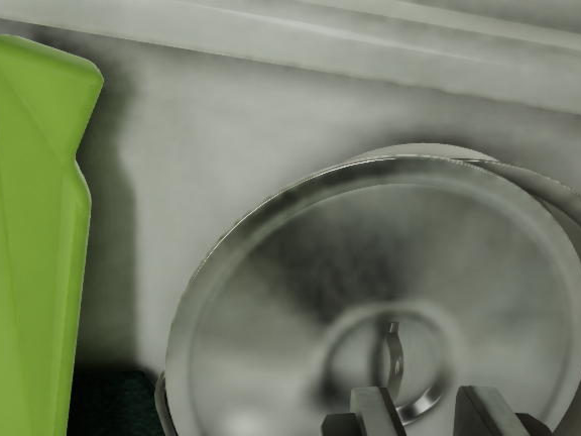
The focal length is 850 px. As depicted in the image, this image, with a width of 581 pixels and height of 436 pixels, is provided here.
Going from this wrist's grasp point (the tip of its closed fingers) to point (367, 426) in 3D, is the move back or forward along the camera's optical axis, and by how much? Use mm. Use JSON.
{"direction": "back", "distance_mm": 21}

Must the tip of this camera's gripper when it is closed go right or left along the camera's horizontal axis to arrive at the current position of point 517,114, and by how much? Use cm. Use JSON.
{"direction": "right", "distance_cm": 3.4}

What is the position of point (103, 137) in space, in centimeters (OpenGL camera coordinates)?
(-4.7, 2.0, -21.5)

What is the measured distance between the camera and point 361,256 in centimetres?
18.2

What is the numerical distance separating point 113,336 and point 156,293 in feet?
0.060

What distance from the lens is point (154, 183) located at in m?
0.220

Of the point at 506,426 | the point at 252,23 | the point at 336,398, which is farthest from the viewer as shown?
the point at 336,398

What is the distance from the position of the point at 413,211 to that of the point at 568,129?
65 mm

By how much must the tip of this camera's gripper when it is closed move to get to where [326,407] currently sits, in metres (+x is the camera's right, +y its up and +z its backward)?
(-0.017, 0.000, -0.028)

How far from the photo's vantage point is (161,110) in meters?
0.213

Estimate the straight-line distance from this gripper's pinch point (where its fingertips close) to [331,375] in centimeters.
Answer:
3.2

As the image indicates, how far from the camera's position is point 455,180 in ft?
0.592

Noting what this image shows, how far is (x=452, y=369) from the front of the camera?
0.196 metres

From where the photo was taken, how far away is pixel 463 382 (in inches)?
7.78

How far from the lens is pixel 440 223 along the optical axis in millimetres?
184

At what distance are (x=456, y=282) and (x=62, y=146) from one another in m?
0.093

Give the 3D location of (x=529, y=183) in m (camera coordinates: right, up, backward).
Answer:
(0.052, 0.008, -0.185)

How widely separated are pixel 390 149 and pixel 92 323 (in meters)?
0.095

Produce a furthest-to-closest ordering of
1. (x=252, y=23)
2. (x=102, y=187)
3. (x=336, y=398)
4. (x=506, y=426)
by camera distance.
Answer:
(x=102, y=187), (x=336, y=398), (x=252, y=23), (x=506, y=426)

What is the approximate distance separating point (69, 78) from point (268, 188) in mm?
61

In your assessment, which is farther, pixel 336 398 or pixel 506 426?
pixel 336 398

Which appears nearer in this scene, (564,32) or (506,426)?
(506,426)

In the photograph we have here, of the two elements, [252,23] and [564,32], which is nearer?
[252,23]

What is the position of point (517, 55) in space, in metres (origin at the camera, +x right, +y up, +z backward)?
(0.049, 0.035, -0.183)

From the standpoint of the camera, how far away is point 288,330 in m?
0.186

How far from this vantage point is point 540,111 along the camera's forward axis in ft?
0.721
